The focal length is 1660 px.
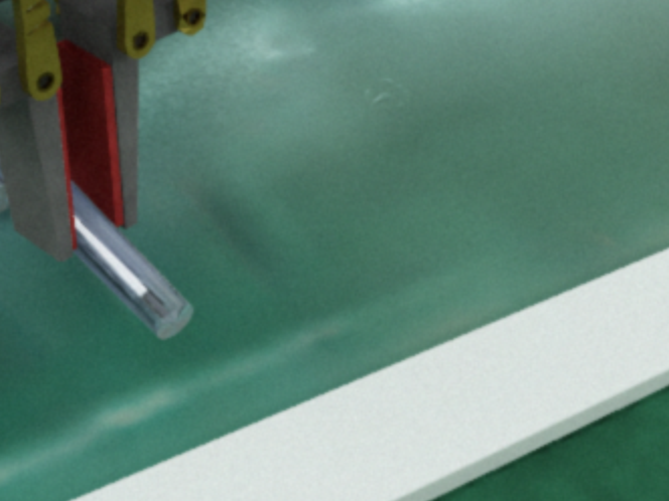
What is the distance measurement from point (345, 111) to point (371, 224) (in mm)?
60

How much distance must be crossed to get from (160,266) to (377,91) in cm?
13.2

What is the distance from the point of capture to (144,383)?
0.539m

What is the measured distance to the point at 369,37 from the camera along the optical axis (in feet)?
2.224

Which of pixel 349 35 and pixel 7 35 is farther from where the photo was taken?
pixel 349 35

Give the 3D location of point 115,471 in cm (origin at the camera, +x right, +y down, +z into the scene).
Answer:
(-6.7, 6.8, 51.4)

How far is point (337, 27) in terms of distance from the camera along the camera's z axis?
0.678 m

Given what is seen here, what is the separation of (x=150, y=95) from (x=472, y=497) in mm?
203

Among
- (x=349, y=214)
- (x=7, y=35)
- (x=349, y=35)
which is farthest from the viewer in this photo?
(x=349, y=35)

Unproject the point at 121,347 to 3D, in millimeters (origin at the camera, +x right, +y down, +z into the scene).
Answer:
(-69, 32, 547)

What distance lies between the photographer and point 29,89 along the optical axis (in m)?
0.446

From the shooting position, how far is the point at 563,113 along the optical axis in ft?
2.193

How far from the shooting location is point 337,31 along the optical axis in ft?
2.220

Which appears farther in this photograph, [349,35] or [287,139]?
[349,35]

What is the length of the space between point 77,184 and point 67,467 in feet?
0.285

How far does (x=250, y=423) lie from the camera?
21.09 inches

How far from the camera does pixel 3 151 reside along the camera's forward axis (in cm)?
48.3
